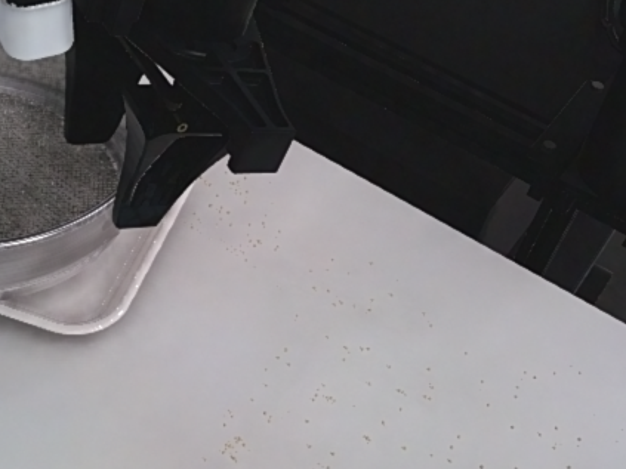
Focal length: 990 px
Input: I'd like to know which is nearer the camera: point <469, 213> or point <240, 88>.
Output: Point <240, 88>
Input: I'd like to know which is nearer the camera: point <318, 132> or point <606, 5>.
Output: Point <606, 5>
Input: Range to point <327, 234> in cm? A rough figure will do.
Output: 61 cm
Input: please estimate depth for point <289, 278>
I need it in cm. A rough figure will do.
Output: 58 cm
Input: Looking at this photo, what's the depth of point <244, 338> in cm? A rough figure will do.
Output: 54 cm
